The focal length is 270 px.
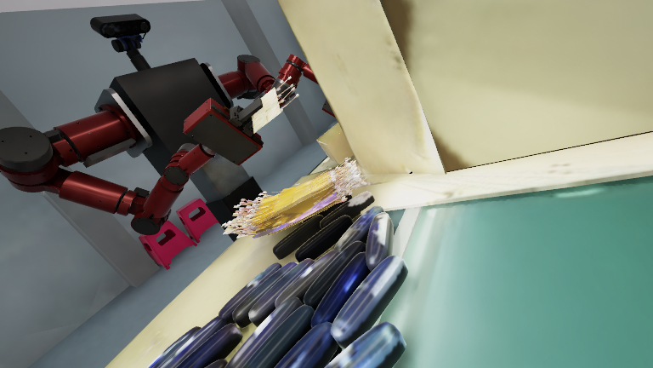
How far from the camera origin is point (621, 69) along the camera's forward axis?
0.887 ft

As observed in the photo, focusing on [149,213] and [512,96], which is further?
[149,213]

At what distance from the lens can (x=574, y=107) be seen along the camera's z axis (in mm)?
304

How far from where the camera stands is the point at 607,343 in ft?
0.549

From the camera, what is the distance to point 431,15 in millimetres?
323

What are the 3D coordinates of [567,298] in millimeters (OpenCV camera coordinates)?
(181, 86, 200)

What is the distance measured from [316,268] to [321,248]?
64 mm

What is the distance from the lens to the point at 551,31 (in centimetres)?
28.0

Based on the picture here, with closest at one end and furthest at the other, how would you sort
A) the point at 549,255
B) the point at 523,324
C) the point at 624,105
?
the point at 523,324, the point at 549,255, the point at 624,105

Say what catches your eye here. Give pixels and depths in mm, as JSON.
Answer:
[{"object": "cream rectangular sheet", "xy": [270, 117], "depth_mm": 531}]

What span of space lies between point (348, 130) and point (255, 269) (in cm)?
31.5

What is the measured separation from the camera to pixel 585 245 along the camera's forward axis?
22.7 cm

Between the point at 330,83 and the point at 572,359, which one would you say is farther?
the point at 330,83

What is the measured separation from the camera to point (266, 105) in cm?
56.2

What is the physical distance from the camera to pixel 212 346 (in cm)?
30.3

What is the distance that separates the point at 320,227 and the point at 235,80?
2.984 feet

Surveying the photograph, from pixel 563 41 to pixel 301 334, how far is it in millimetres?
407

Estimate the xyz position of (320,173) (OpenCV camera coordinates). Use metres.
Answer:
(-0.019, -0.031, 0.785)
